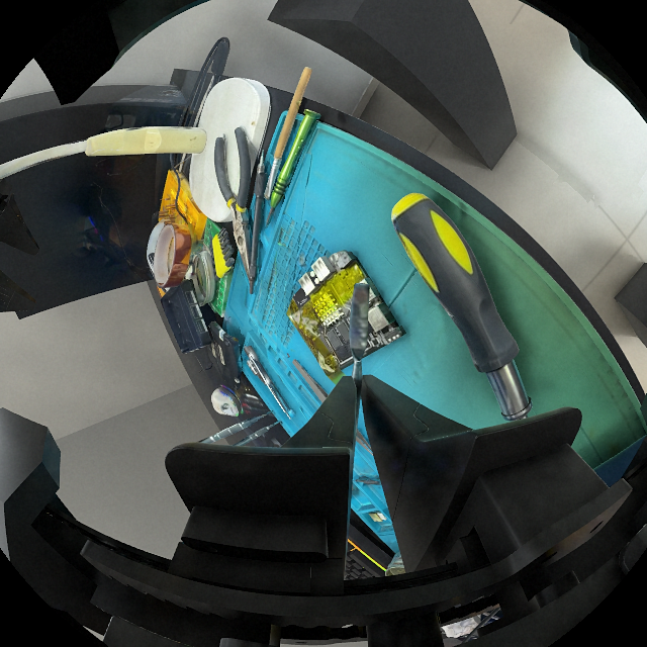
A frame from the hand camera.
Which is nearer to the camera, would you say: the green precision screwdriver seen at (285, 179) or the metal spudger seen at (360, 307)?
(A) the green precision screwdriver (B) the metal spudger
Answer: B
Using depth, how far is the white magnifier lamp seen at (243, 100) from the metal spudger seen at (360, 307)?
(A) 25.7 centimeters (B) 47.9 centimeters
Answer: A
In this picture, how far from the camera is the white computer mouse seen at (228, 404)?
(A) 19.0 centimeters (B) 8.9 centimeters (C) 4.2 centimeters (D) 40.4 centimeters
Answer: D
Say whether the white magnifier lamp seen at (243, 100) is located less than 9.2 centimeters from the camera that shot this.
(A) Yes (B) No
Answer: B
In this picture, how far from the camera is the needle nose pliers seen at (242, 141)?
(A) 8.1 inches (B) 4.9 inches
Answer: A
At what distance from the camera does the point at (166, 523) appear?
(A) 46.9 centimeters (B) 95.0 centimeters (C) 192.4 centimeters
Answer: B
